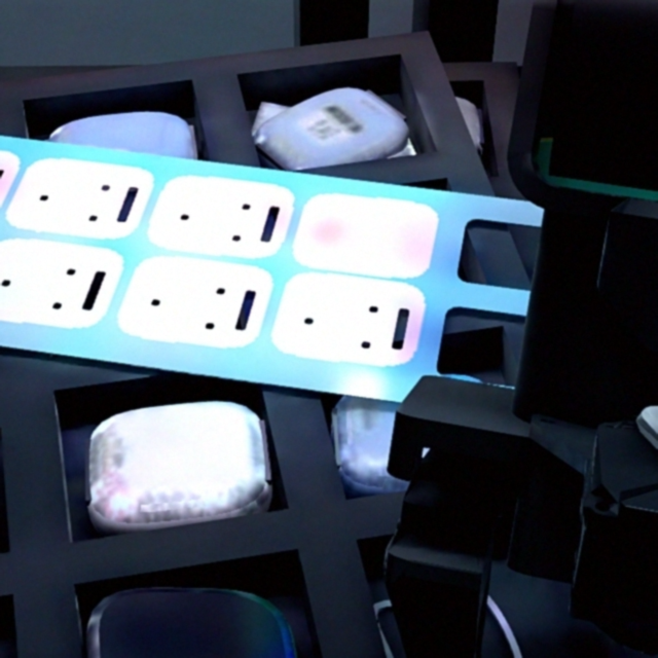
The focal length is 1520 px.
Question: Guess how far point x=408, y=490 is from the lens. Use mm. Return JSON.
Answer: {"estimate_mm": 339}

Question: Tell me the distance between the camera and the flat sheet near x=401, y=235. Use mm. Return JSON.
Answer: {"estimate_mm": 497}

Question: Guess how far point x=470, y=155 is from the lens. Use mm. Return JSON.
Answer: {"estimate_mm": 529}

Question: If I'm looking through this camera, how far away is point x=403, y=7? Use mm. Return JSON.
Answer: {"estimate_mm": 2059}

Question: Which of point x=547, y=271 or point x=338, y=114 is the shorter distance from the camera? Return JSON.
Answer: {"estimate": "point x=547, y=271"}

